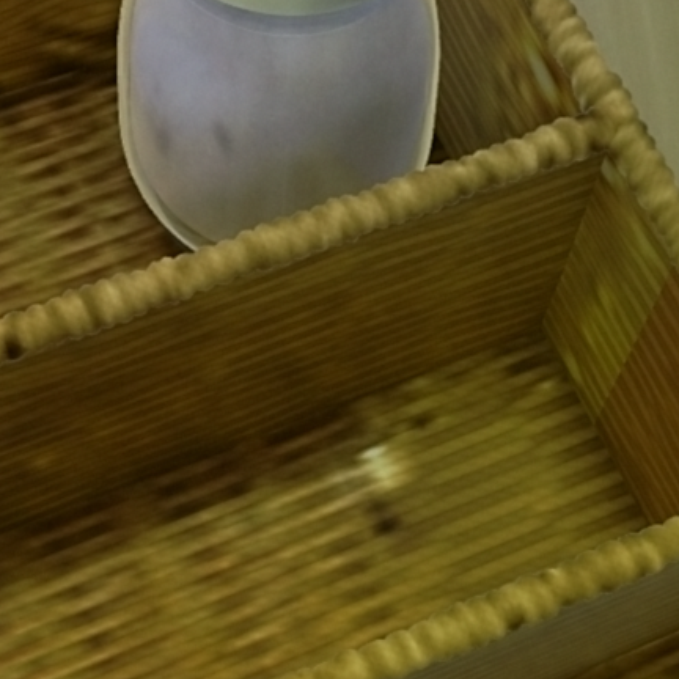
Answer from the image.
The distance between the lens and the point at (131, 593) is 11.9 inches.
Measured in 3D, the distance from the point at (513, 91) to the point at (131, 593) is 4.6 inches.
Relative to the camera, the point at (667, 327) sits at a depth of 10.8 inches.
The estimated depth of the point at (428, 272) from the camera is 11.2 inches.
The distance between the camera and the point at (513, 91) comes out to 11.9 inches.
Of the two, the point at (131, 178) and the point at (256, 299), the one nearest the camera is the point at (256, 299).
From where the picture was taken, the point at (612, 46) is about 14.7 inches away.
